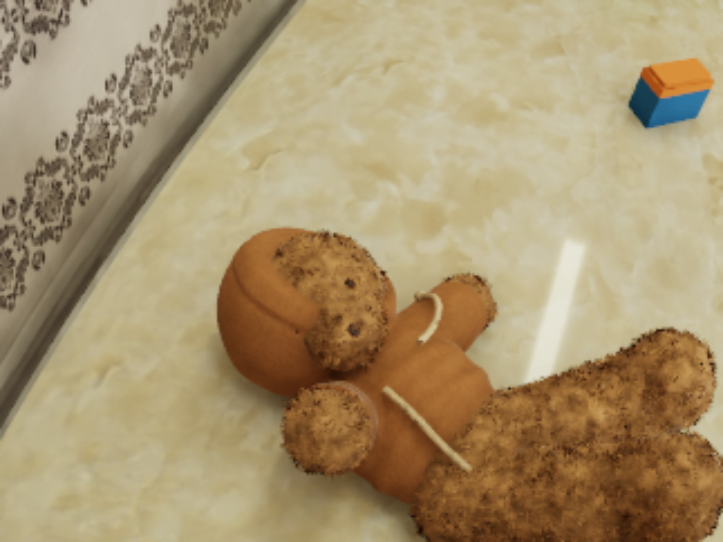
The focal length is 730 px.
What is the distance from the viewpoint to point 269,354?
395 mm

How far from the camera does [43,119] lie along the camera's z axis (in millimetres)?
422

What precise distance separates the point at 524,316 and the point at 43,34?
368 millimetres

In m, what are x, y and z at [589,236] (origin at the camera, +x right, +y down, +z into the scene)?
(0.176, -0.027, 0.542)

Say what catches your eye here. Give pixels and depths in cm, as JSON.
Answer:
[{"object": "brown plush toy", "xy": [594, 466], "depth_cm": 33.0}]

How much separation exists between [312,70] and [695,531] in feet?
1.62

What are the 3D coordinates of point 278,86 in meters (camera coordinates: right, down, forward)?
(-0.073, -0.162, 0.622)

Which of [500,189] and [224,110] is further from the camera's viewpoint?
[224,110]

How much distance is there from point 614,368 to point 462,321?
3.94 inches

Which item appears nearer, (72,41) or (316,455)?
(316,455)

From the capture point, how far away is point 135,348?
47.7 cm

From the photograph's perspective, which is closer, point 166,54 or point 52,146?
point 52,146

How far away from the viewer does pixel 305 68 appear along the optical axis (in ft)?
2.09

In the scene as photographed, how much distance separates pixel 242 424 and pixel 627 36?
54.3 centimetres

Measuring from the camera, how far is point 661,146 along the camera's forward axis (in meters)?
0.60

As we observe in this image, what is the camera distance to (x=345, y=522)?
0.42 meters

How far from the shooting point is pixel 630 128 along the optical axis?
0.61 m

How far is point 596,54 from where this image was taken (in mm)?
668
